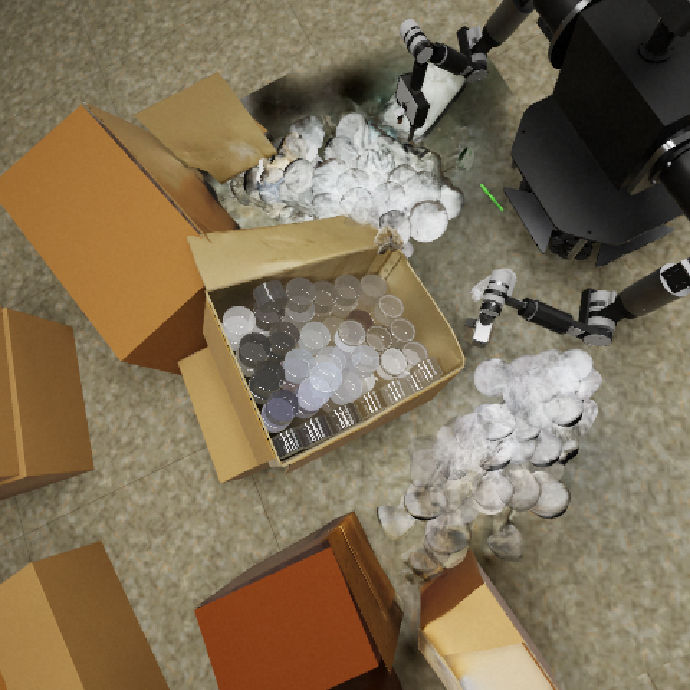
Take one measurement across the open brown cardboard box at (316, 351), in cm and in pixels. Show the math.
Actual size ≈ 69.8 cm
Endpoints: (227, 389), (435, 302)
Size in the image = √((435 − 227)² + (389 − 302)²) = 225 px
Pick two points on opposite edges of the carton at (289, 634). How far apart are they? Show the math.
Actual size ≈ 55.6 cm
Endpoints: (214, 675), (390, 581)
Size in the image = √((390 − 214)² + (675 − 581)²) = 200 px
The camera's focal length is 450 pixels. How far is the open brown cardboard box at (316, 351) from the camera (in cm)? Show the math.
Depth = focal length × actual size ÷ size in the image = 450 × 69.8 ÷ 225 = 139.6 cm
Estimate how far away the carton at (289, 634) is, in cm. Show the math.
Depth = focal length × actual size ÷ size in the image = 450 × 55.6 ÷ 200 = 125.1 cm
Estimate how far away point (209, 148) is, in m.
1.718
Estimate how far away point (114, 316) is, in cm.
136.4
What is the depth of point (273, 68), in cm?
197.6
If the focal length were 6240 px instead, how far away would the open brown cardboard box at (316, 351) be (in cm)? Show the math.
Depth = focal length × actual size ÷ size in the image = 6240 × 69.8 ÷ 225 = 1935.8 cm
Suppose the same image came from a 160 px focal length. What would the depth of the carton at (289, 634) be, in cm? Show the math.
Depth = focal length × actual size ÷ size in the image = 160 × 55.6 ÷ 200 = 44.5 cm
